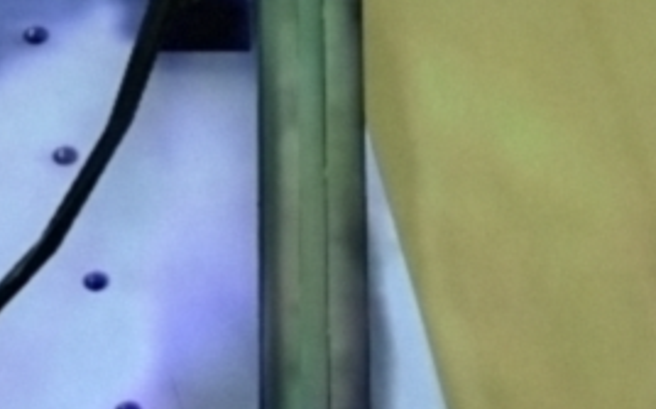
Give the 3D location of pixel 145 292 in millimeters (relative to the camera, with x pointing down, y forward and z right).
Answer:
(21, 1195, -43)

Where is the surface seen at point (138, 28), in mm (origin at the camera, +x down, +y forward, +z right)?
(-43, 1250, -47)

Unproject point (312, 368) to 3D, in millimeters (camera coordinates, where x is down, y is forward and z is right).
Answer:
(37, 1159, -4)

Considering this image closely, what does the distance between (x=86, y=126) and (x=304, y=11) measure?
0.196ft

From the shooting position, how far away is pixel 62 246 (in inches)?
47.39

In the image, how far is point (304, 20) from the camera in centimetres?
123.0

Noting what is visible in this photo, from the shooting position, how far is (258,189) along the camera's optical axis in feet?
3.916

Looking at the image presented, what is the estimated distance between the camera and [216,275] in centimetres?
119.9

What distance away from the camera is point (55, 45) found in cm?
124.6

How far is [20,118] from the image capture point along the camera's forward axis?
1.230 meters

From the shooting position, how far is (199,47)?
4.076 feet

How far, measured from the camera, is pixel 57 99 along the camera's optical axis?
1234 mm

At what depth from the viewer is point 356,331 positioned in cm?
115.6
